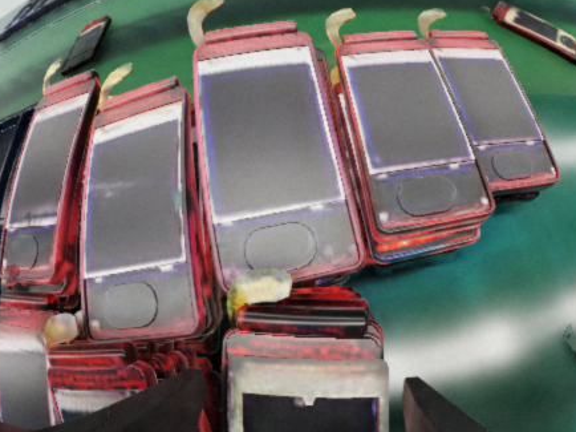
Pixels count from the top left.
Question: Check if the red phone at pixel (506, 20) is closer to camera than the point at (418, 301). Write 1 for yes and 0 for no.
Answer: 0

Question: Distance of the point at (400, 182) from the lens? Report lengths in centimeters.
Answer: 12.7 cm

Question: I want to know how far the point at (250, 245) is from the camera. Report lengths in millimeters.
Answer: 114 mm

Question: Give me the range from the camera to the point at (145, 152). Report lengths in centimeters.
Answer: 12.7 cm

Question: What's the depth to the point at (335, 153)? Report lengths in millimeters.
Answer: 120 mm

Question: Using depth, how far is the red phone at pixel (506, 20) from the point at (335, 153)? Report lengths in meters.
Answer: 0.299 m

